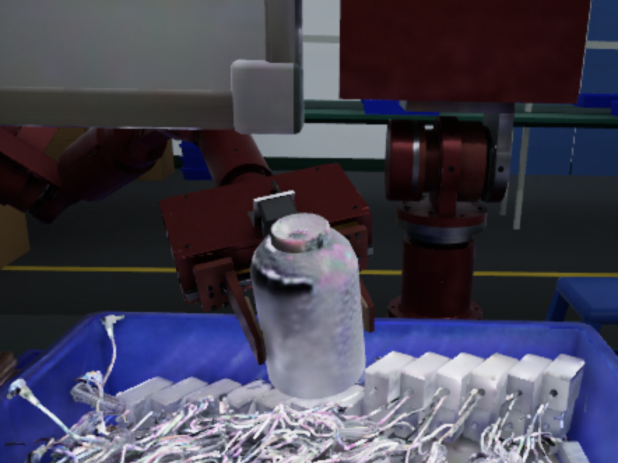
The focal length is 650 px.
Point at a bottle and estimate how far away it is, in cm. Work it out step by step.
Position in the image: (330, 332)
Edges: (258, 321), (361, 309)
Apparent size = sqrt((361 - 258)^2 + (321 - 309)^2) = 104 px
Physical size: about 6.3 cm
Distance from the camera = focal length * physical size / apparent size = 650 * 6.3 / 104 = 39.4 cm
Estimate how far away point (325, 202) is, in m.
0.479
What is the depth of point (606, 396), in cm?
56.3
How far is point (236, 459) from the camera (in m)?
0.556
